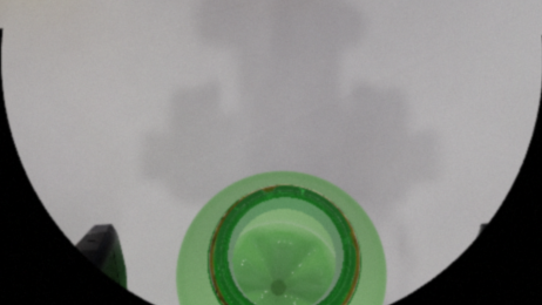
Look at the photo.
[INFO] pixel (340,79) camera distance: 394 millimeters
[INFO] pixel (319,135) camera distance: 387 millimeters
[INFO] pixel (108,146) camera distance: 387 millimeters
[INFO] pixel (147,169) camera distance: 384 millimeters
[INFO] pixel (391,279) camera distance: 371 millimeters
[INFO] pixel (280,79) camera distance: 394 millimeters
